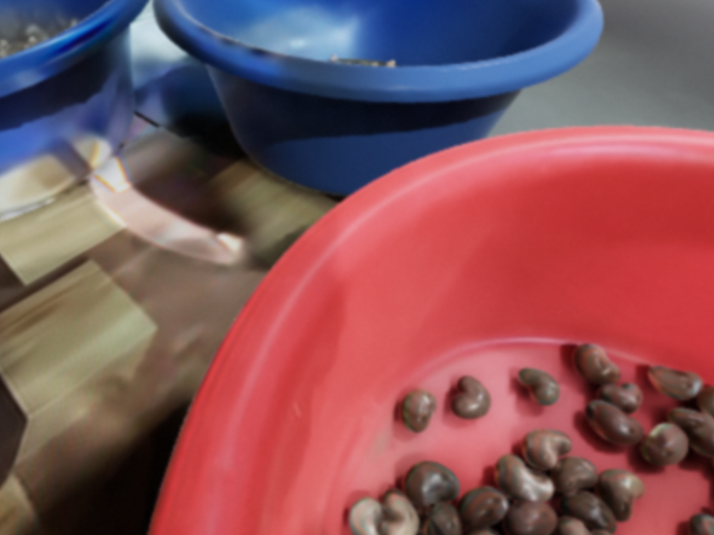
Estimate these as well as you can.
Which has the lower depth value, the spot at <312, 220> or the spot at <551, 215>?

spot at <551, 215>

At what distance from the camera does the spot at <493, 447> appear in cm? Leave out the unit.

30.1

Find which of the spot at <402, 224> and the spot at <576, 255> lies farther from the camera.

spot at <576, 255>

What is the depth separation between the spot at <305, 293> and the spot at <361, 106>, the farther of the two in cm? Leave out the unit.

16.5

